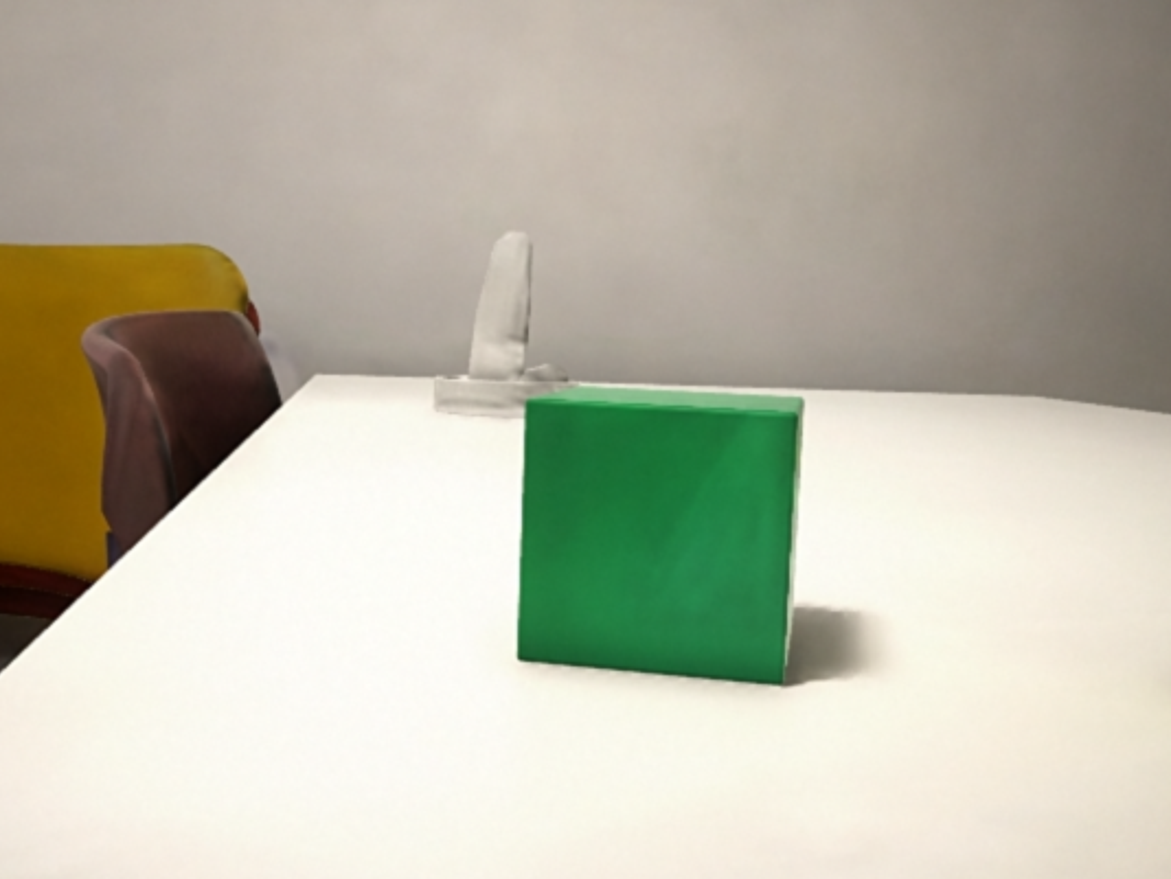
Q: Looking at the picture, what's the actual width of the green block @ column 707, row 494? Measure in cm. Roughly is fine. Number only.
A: 5
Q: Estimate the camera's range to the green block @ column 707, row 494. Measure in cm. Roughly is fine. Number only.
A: 22
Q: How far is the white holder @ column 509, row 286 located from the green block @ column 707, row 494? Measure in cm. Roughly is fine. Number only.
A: 59
